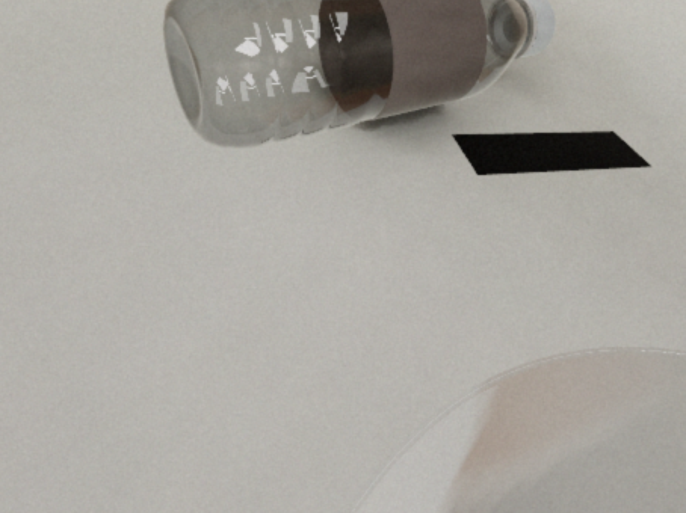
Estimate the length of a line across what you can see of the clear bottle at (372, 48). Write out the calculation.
True size: about 15.9 cm
Opposite edges: (169, 69), (536, 32)
Size in pixels = sqrt((536 - 169)^2 + (69 - 32)^2) = 369 px
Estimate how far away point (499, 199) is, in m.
0.185
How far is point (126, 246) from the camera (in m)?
0.145
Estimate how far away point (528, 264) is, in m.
0.161
